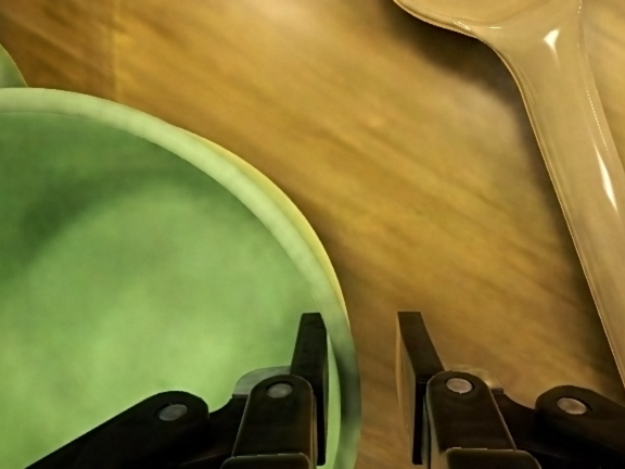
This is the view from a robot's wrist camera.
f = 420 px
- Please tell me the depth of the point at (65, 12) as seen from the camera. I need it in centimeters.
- 15.2 centimeters
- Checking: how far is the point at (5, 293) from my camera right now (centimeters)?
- 17.0 centimeters
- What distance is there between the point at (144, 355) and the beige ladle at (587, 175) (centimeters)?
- 16.8 centimeters
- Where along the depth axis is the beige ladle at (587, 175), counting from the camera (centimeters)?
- 11.4 centimeters
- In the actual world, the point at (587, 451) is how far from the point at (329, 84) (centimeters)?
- 12.1 centimeters
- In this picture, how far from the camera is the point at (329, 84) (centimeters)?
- 14.1 centimeters
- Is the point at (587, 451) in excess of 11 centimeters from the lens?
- no
